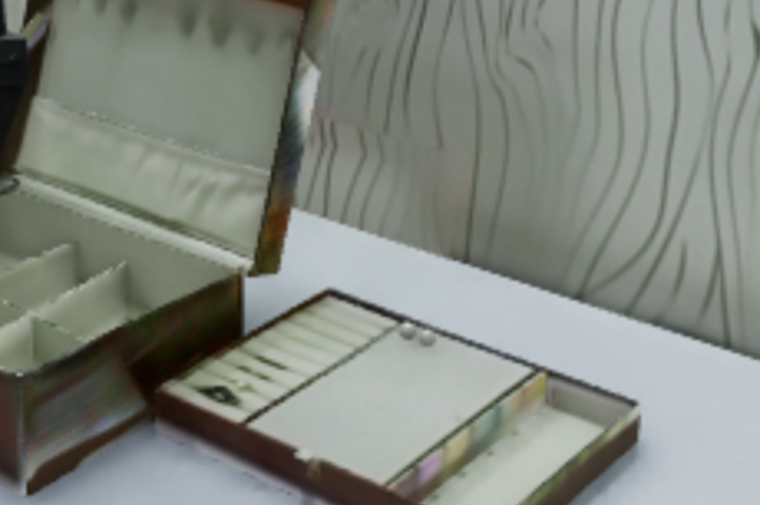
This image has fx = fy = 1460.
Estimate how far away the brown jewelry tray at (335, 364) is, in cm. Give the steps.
True size ≈ 22.1 cm
Opposite edges: (206, 359), (574, 496)
Apparent size = sqrt((574 - 206)^2 + (496 - 359)^2) = 393 px
Distance from the camera = focal length * true size / apparent size = 1460 * 22.1 / 393 = 82.1 cm
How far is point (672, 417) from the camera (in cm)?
84.2
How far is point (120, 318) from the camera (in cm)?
92.2
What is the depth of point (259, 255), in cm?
86.5
